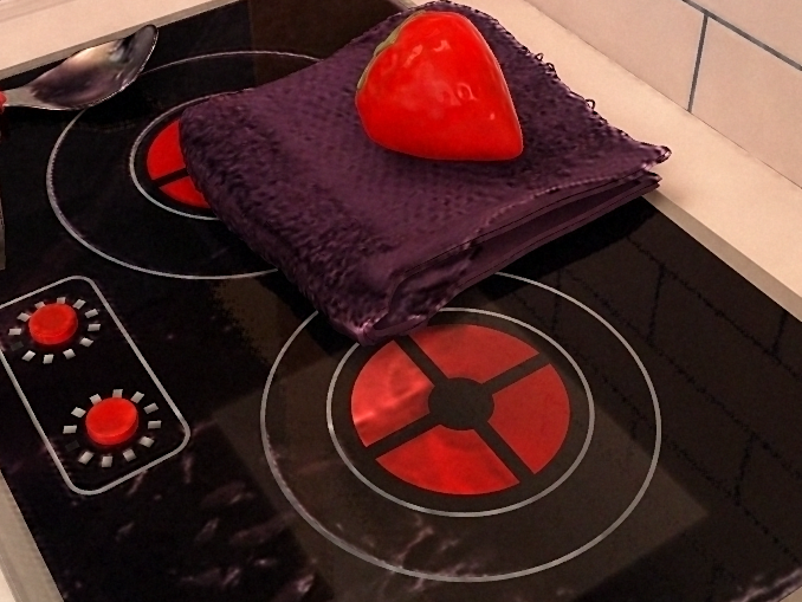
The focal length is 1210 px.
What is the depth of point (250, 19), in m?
0.415
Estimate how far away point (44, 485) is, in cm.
26.5
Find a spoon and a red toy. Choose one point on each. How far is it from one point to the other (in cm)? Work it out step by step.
Spoon: pixel (84, 73), depth: about 38.6 cm
Red toy: pixel (434, 53), depth: about 30.7 cm
Difference across the image: about 10.6 cm
Depth difference = 38.6 - 30.7 = 7.9 cm
Straight-line distance = sqrt(difference across the image^2 + depth difference^2) = sqrt(10.6^2 + 7.9^2) = 13.2 cm
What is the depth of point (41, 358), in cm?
29.4
